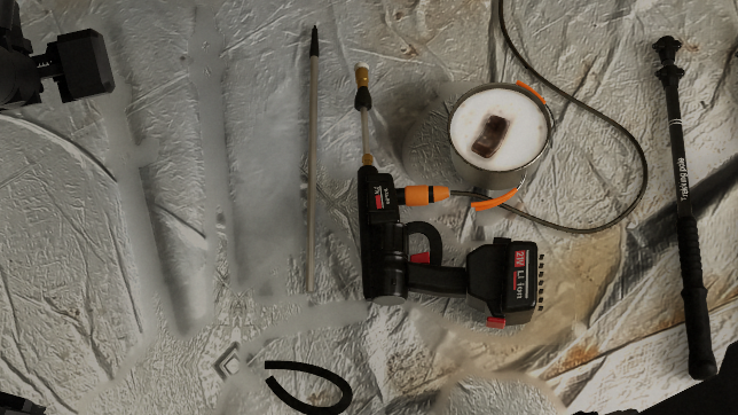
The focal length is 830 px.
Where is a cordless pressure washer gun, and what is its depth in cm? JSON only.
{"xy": [505, 266], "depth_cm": 96.5}
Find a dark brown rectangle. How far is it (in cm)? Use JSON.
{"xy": [491, 138], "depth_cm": 102.4}
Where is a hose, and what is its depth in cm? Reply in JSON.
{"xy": [646, 175], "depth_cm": 104.6}
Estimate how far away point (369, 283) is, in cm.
101.1
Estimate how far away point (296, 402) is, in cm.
100.8
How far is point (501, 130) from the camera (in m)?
1.027
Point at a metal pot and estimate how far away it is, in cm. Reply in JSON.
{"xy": [513, 104], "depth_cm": 104.0}
